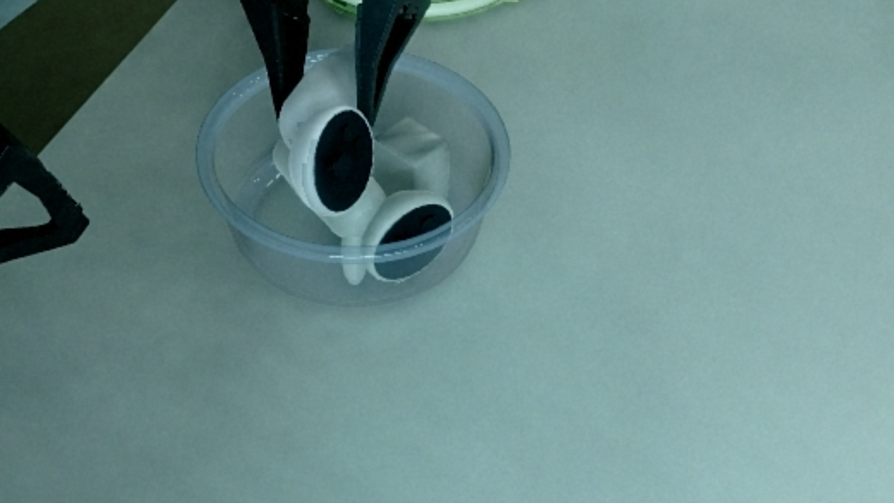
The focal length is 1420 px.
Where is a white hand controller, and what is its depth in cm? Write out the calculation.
Location: (321, 177)
Edges: (283, 140), (368, 124)
Apparent span = sqrt((368 - 283)^2 + (140 - 124)^2) = 86 px
True span: about 4.5 cm
Distance = focal length * true span / apparent span = 1420 * 4.5 / 86 = 74.3 cm
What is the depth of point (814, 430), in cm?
68.7
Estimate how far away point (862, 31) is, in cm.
92.9
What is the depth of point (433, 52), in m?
0.93
